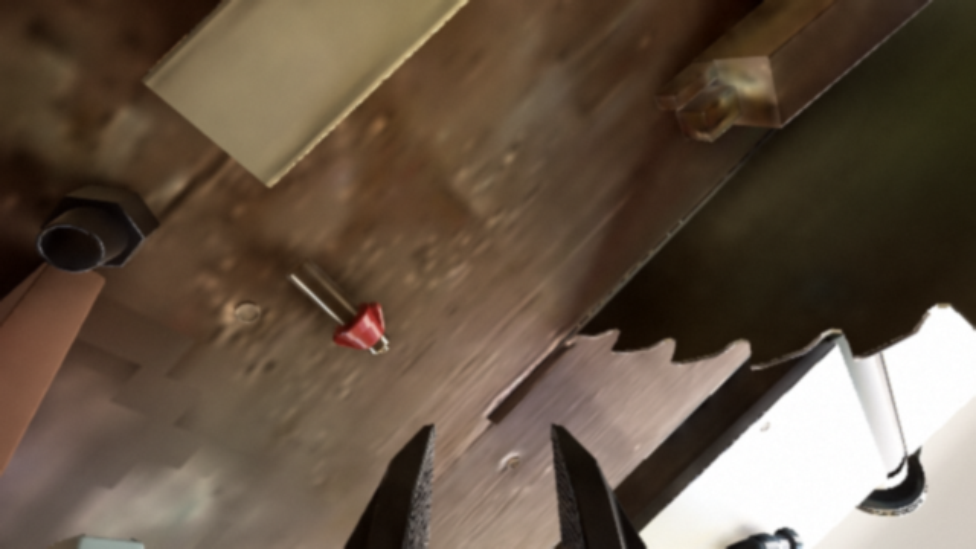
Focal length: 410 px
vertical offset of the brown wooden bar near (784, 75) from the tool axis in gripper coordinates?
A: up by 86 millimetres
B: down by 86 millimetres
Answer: A
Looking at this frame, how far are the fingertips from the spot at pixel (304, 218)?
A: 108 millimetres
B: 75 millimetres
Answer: A
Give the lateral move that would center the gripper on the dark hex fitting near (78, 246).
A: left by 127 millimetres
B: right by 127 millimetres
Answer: A
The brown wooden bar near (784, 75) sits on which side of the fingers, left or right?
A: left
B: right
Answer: B
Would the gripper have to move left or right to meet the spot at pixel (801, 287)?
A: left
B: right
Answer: B
